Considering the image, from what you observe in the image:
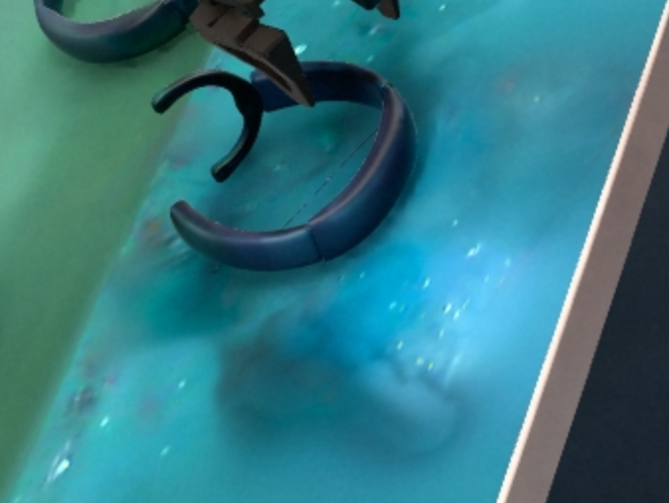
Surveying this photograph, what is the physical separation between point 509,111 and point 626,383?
0.96 metres

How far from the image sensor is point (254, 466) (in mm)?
1762

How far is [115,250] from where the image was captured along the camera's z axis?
6.515ft

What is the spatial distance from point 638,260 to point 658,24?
106.1 cm

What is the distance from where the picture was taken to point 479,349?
68.43 inches

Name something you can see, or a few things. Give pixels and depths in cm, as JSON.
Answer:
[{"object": "dark blue open ring", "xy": [398, 153], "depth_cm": 185.9}]

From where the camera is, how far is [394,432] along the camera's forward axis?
5.655 feet

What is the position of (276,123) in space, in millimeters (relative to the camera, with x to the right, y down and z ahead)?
(-37, -81, 1992)

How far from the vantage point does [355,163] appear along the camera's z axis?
1.92 meters

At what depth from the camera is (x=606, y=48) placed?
187.7cm

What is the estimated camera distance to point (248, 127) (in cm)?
196.4

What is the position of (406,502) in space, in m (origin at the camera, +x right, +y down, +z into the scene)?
(0.039, 0.134, 1.679)

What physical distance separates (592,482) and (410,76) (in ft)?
2.82

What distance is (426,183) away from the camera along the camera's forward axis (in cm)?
187.0
